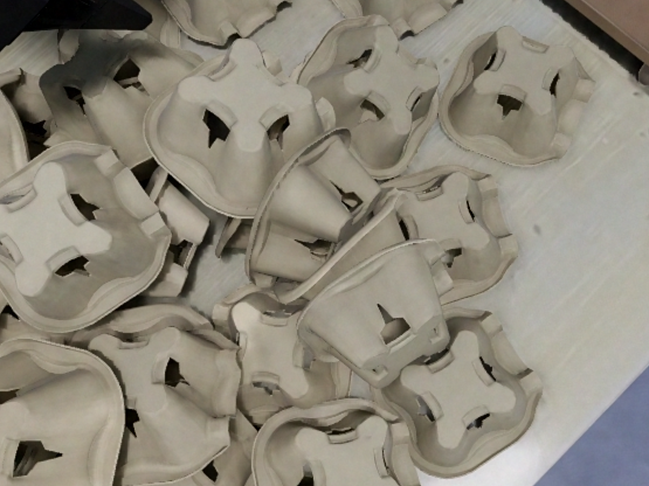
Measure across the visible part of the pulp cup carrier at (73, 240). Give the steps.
Physical size ~ 10.9 cm
Endpoints: (21, 167), (119, 305)
Size in pixels = sqrt((119 - 21)**2 + (305 - 167)**2) = 169 px
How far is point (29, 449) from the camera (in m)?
0.394
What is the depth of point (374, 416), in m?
0.397
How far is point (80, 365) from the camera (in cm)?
35.8
